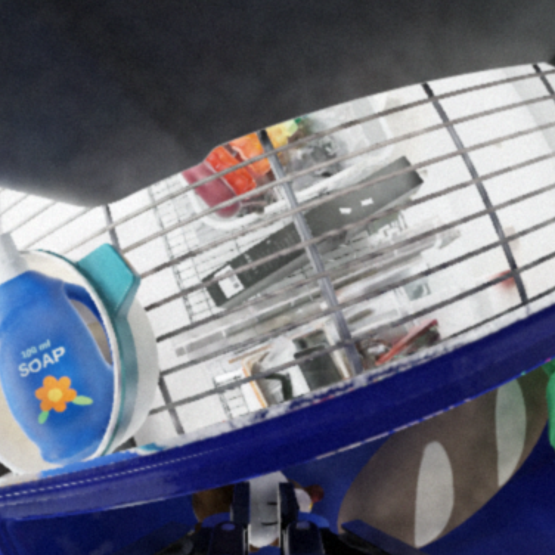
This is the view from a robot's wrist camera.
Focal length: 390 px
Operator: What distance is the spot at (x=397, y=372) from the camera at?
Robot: 7.7 centimetres
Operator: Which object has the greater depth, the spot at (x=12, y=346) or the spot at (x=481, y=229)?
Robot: The spot at (x=481, y=229)
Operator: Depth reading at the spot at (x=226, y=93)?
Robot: 16.3 centimetres
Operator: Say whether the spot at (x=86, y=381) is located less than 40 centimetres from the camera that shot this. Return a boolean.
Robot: True
